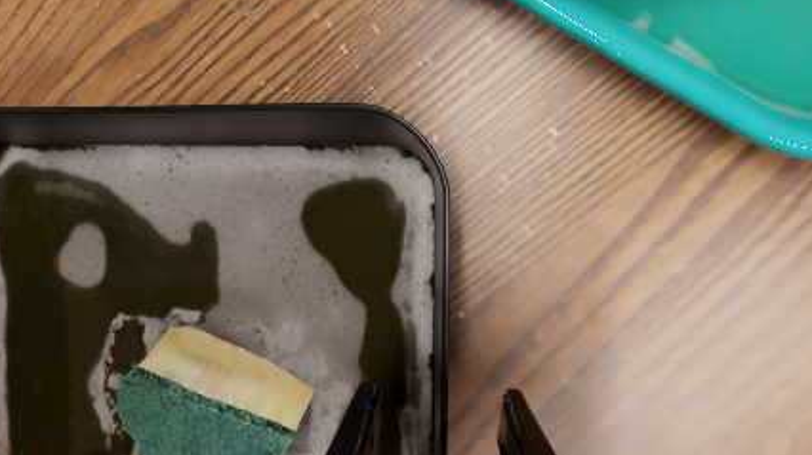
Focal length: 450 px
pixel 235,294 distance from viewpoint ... 0.156 m
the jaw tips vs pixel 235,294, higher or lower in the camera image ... Lower
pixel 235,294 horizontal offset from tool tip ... Left by 0.070 m
